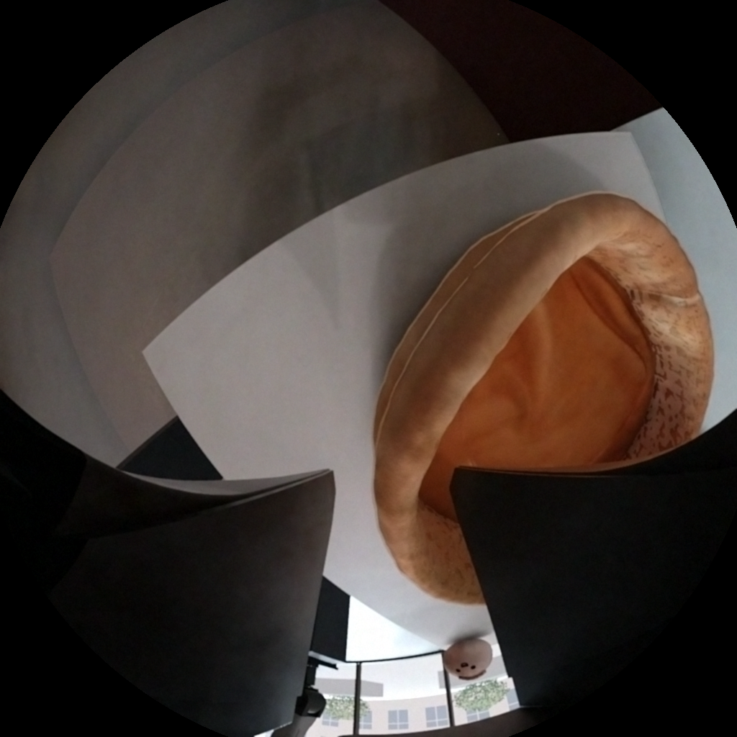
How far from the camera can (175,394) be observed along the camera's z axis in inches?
5.82

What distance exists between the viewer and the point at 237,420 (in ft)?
0.497

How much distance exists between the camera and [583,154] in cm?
9.2

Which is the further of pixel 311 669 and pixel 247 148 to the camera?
pixel 247 148

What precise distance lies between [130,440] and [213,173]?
4.699 ft

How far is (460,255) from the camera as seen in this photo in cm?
12.0

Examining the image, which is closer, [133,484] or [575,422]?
[133,484]

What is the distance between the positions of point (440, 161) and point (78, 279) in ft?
6.048

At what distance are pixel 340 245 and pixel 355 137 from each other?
36.03 inches

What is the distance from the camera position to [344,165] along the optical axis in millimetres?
720

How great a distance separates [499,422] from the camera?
142 millimetres

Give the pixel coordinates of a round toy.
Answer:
(463,661)

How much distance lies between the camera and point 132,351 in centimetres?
93.1

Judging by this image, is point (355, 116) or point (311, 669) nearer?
point (311, 669)

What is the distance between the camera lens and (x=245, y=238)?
0.799m

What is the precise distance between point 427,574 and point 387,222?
162 millimetres

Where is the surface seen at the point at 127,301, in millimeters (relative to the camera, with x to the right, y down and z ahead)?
(-1092, -301, 859)

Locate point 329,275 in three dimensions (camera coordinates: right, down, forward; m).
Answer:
(-0.019, -0.045, 0.125)
